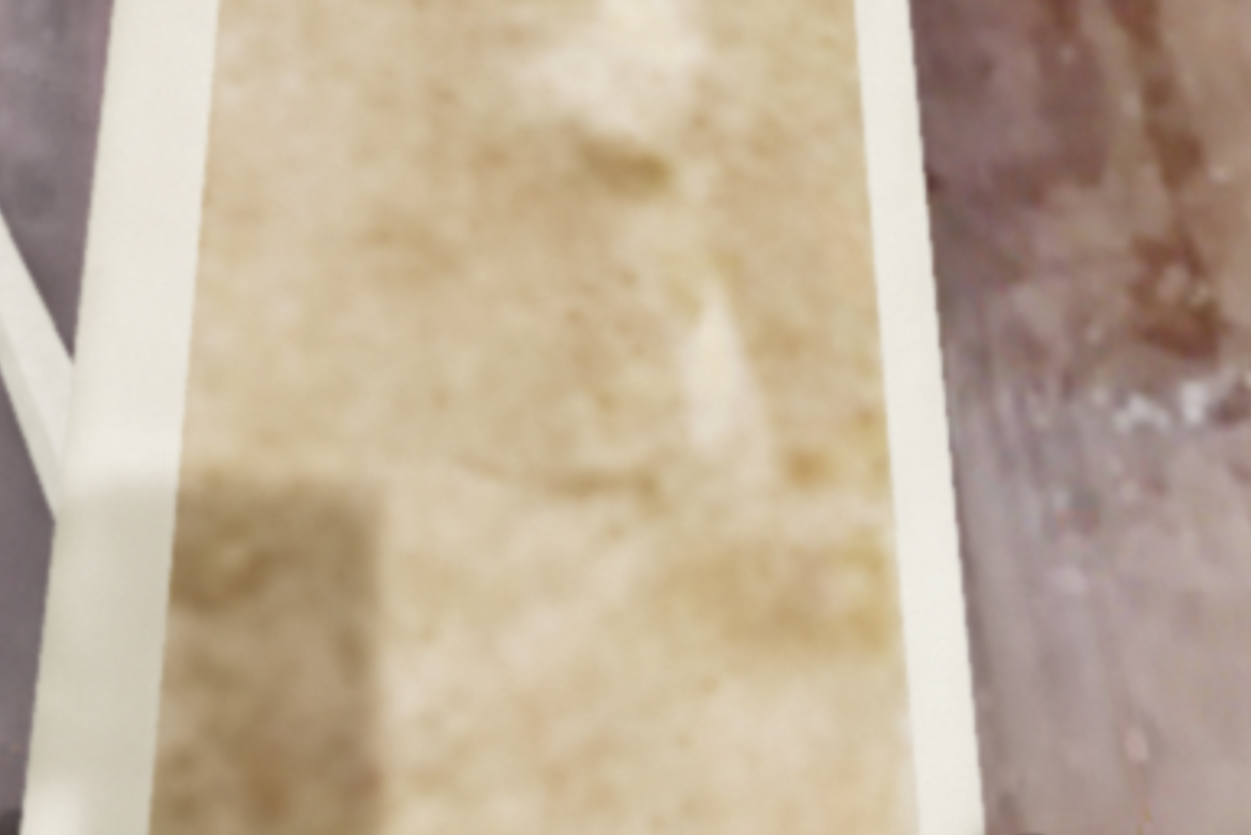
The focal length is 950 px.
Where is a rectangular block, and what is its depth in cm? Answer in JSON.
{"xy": [511, 531], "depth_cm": 9.6}
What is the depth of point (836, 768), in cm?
10.0
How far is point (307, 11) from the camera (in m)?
0.103
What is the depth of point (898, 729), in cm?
10.3
